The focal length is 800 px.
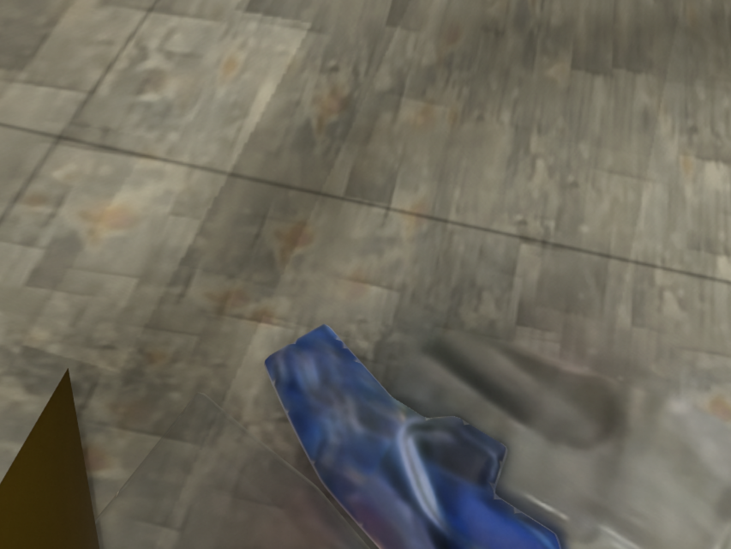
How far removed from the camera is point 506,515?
50.5 cm

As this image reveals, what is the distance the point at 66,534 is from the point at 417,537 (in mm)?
204

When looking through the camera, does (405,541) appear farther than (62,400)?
No

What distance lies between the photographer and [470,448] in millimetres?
528

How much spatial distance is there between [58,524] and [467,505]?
244 mm

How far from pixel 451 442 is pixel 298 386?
11.2cm

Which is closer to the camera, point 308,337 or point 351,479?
point 351,479

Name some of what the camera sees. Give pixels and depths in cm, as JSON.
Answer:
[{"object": "blue bag", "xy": [429, 505], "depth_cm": 49.7}]

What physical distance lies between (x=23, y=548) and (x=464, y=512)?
0.253 meters

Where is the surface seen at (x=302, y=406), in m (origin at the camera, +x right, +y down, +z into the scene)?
(-0.043, 0.090, 0.547)

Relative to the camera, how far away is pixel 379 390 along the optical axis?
552 millimetres

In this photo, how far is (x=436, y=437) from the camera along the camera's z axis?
53.0 centimetres

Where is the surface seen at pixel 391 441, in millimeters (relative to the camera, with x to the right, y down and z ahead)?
(17, 110, 525)

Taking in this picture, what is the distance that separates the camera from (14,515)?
0.441m

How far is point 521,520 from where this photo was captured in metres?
0.505

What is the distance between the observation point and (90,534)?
0.496m

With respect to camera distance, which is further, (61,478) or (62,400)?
(62,400)

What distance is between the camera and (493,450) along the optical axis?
52.9 cm
